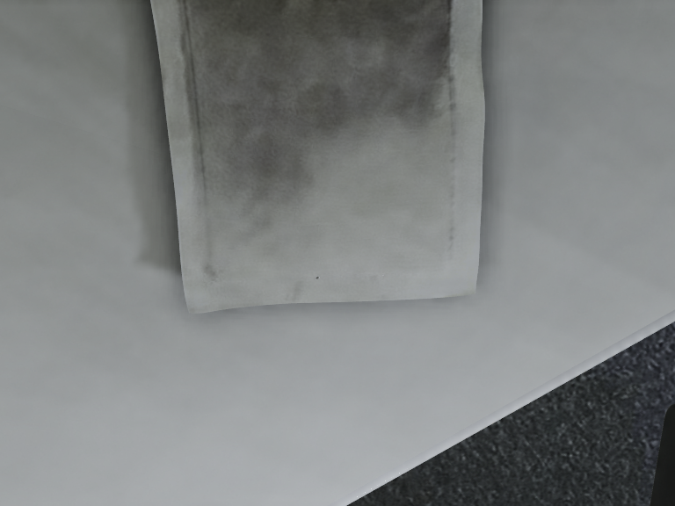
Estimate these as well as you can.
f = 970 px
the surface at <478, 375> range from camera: 22.9 cm
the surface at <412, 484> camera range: 137.7 cm
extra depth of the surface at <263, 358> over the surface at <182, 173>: 3.0 cm
